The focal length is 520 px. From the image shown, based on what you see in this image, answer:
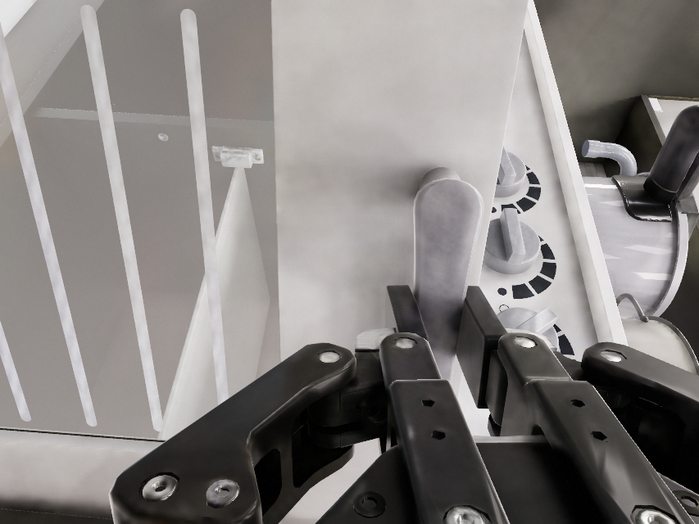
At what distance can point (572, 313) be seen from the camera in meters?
0.327

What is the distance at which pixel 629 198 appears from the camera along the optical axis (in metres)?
0.405

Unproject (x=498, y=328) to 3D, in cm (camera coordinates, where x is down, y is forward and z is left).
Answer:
(1.8, 13.7, -3.9)

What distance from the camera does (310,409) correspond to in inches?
4.71

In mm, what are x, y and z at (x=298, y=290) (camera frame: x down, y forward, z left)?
(10, 192, 19)

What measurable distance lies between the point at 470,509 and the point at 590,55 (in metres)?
0.721

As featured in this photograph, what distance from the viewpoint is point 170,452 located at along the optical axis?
88 millimetres

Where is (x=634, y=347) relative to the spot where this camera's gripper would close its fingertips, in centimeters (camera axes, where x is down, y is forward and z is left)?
(3.8, 16.2, -15.4)

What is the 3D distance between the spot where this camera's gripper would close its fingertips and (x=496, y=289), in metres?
0.180

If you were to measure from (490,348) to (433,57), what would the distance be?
0.280ft

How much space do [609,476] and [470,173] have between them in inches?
4.31

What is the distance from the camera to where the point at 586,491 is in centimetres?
7.7

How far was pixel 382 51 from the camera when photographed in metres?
0.153

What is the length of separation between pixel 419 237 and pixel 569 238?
251mm

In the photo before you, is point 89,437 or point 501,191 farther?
point 501,191

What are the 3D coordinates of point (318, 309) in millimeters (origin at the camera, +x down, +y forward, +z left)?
(18, 196, 12)

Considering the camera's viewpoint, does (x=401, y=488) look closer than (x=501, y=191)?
Yes

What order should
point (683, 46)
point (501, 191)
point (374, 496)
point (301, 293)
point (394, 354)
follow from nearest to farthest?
1. point (374, 496)
2. point (394, 354)
3. point (301, 293)
4. point (501, 191)
5. point (683, 46)

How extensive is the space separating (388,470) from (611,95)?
2.478ft

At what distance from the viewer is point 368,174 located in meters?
0.171

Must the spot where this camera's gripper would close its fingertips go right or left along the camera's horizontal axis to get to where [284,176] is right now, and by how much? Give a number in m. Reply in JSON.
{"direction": "left", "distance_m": 0.048}

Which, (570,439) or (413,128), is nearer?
(570,439)

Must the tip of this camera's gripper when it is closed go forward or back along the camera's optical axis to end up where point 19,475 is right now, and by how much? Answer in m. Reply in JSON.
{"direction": "forward", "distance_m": 0.079}

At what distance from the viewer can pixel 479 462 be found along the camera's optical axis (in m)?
0.080

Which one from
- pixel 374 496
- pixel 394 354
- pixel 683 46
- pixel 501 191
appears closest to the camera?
pixel 374 496

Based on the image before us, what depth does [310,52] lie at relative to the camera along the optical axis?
0.155 m

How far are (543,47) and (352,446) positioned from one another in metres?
0.464
